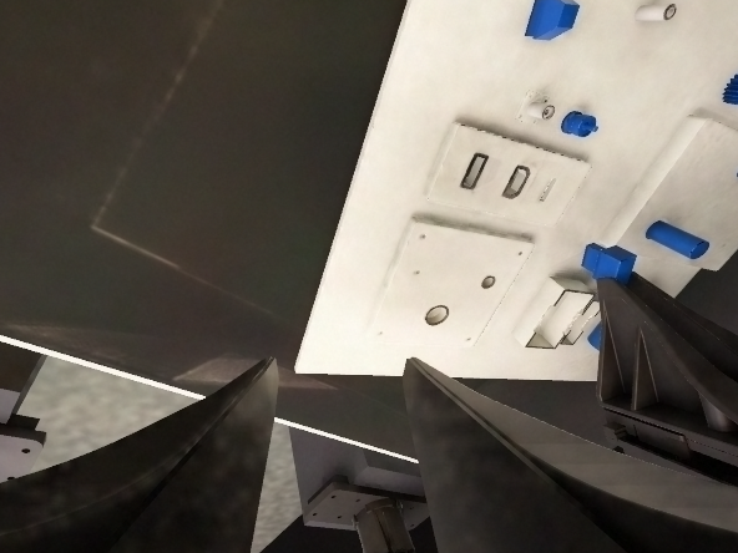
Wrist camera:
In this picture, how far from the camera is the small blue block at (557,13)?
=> About 8.3 inches
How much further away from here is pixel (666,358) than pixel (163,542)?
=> About 7.3 inches
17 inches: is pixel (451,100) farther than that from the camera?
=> Nope
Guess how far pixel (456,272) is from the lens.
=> About 12.0 inches
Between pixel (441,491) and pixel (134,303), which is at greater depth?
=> Pixel (134,303)
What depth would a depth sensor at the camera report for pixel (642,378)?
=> About 9.2 inches
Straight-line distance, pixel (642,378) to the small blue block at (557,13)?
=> About 8.0 inches
